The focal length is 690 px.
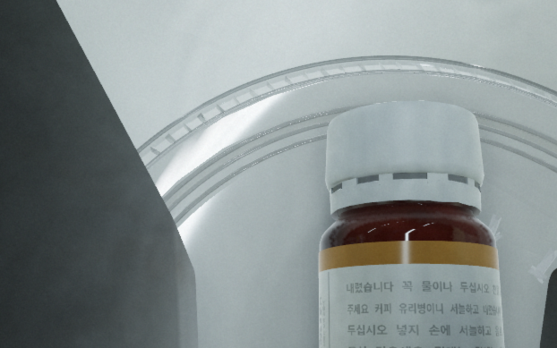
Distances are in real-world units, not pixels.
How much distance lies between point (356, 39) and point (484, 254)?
4.9 centimetres

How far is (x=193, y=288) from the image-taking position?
81mm

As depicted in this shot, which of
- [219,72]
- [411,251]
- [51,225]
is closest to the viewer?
[51,225]

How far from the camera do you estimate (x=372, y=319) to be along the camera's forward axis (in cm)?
8.3

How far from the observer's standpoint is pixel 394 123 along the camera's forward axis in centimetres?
8.9

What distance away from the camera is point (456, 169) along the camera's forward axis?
8.9 centimetres

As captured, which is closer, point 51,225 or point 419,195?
point 51,225

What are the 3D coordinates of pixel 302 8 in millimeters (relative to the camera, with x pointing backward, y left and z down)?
(-122, -4, -29)

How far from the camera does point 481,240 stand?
0.285 feet

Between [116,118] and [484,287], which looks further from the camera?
[484,287]

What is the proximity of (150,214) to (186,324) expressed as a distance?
0.89 inches

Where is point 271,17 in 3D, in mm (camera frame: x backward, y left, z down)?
(-121, 1, -28)

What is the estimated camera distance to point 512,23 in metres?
0.121

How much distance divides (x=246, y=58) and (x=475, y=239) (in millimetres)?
53

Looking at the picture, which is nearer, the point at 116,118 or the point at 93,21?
the point at 116,118

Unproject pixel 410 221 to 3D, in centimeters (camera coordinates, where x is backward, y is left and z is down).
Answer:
(-8.5, -1.6, 0.6)

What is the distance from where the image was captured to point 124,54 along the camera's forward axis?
0.393 feet

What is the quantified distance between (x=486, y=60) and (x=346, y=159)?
4.2 cm

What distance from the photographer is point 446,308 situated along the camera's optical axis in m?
0.082

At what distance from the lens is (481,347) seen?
83 millimetres

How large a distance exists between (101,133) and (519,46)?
0.096 meters

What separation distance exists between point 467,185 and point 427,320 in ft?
0.063

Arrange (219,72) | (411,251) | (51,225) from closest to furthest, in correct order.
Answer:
(51,225)
(411,251)
(219,72)
